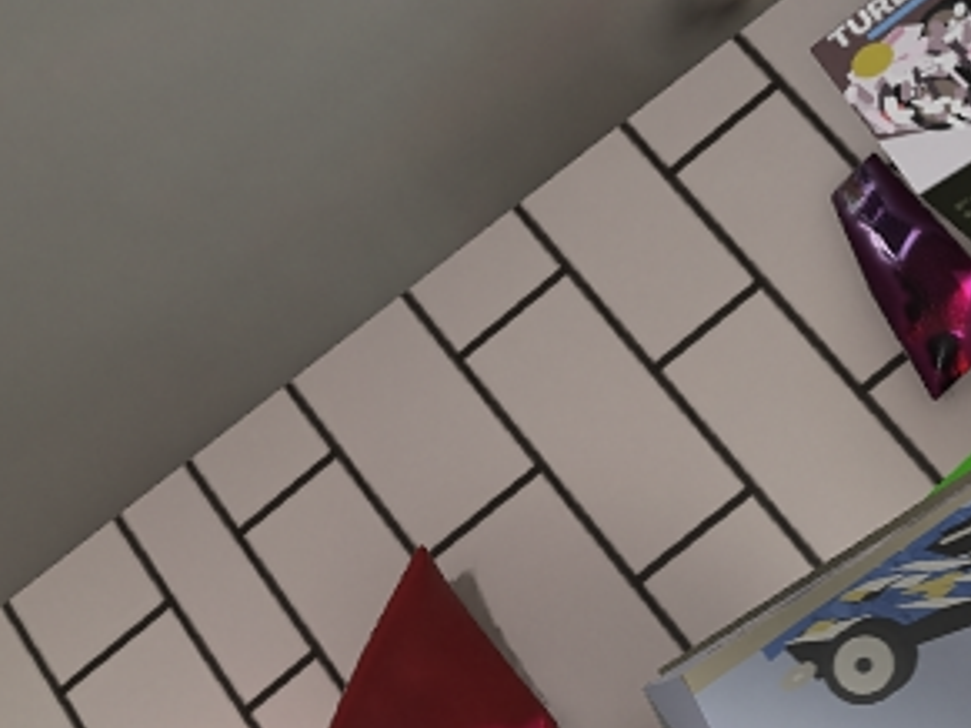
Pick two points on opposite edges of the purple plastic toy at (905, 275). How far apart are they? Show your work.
Real span ≈ 4.8 cm
Opposite edges: (870, 296), (960, 243)
Span in pixels = sqrt((960 - 870)^2 + (296 - 243)^2) = 104 px
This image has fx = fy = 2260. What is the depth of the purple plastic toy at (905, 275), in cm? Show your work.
Distance = focal length * real span / span in pixels = 2260 * 4.8 / 104 = 104.3 cm
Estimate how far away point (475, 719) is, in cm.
106.6
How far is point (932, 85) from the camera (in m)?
1.084
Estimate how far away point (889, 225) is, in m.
1.097
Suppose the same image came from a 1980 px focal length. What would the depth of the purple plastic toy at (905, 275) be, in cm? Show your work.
Distance = focal length * real span / span in pixels = 1980 * 4.8 / 104 = 91.4 cm
